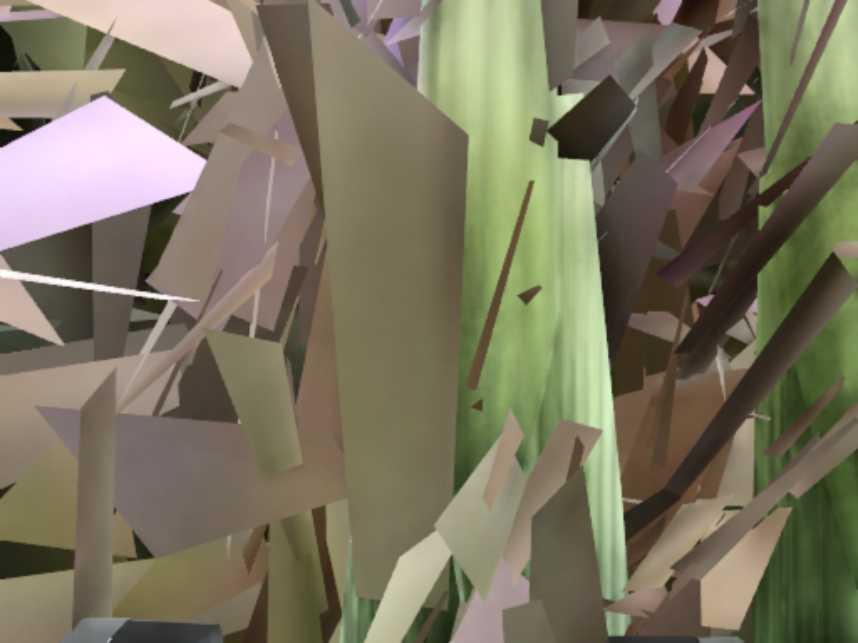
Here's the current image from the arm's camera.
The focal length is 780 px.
Prompt: Is the spot at 557,397 higher or lower than the gripper's aim point in the wrist camera, and by what distance?
A: 2.8 cm up
B: 2.8 cm down
Response: A

Prompt: Does the spot at 557,397 lie left or right of the jaws?
A: left
B: right
Response: B

Prompt: Left/right offset of the spot at 475,215 with respect to the end effector in centimeters?
Response: 0.8 cm to the right

Prompt: What up/down adjustment of the end effector, in its own frame, centers it on the spot at 475,215?
A: 5.3 cm up
B: 5.3 cm down
Response: A

